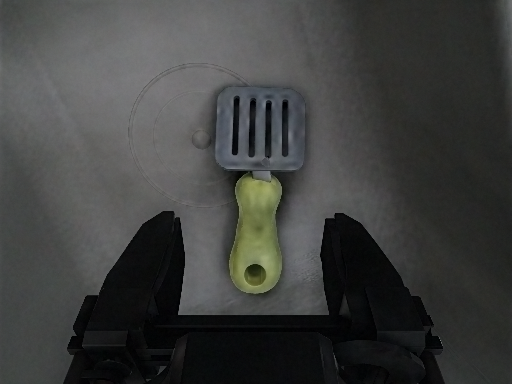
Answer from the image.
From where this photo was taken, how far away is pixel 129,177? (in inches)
6.2 in

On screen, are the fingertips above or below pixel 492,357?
above

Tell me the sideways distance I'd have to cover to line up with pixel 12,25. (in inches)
left by 3.6 in

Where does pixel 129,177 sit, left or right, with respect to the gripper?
left

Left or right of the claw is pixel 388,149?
right

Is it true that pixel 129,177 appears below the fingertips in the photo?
no

